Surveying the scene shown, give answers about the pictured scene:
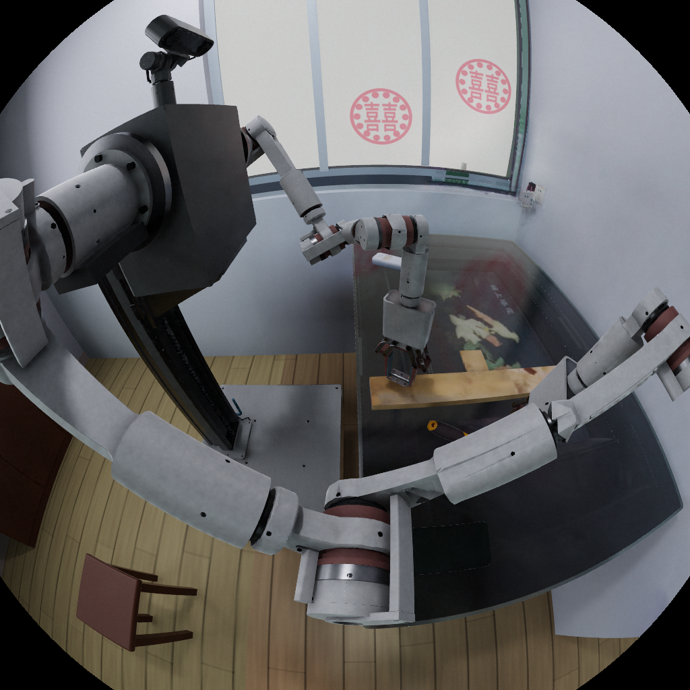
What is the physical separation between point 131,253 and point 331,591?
0.49 m

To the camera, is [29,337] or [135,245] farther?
[135,245]

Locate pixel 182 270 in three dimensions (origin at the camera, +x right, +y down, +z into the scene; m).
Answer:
(-0.241, -0.111, 0.370)

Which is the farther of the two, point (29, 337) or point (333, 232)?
point (333, 232)

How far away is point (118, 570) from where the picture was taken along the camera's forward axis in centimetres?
54.1

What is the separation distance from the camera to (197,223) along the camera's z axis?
335 millimetres

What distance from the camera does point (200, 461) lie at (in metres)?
0.17

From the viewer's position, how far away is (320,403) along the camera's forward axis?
114.1 centimetres

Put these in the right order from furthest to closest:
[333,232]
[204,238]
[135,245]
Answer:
[333,232] > [204,238] > [135,245]

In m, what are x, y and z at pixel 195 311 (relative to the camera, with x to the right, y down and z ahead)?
(-0.954, -0.213, 1.652)

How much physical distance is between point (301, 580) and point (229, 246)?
1.578 feet

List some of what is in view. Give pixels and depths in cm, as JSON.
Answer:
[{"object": "black rectangular slab", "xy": [434, 558], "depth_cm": 36.0}]

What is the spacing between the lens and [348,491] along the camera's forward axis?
23.4 cm

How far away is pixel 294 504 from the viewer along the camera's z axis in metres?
0.19

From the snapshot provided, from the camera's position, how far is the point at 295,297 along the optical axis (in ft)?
5.22

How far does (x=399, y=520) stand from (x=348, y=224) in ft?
1.73

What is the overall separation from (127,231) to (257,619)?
55.25 inches

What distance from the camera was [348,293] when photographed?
1.57 metres
